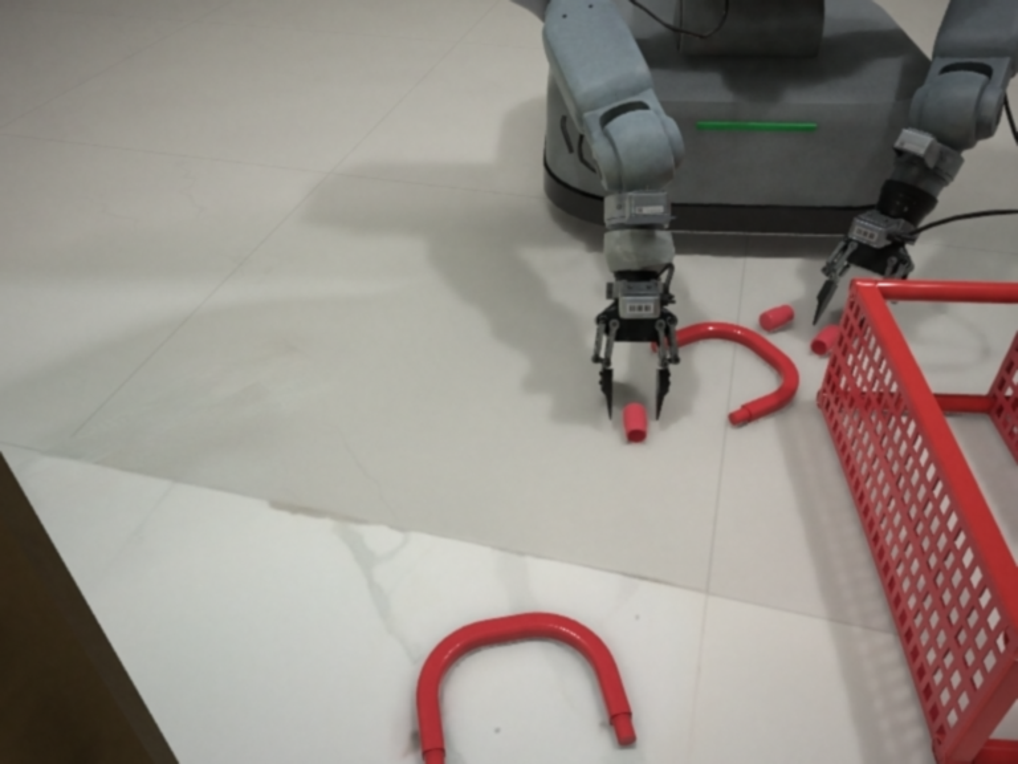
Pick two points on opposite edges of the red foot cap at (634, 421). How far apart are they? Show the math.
Real size ~ 4.6 cm
Opposite edges: (634, 403), (634, 442)
Apparent size = 442 - 403 = 39 px
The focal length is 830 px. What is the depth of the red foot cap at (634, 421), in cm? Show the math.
Depth = focal length * real size / apparent size = 830 * 4.6 / 39 = 97.9 cm
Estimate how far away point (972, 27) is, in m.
1.01
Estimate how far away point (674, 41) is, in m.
1.23
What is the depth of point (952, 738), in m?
0.64
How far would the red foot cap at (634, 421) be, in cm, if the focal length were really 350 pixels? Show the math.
Depth = focal length * real size / apparent size = 350 * 4.6 / 39 = 41.3 cm
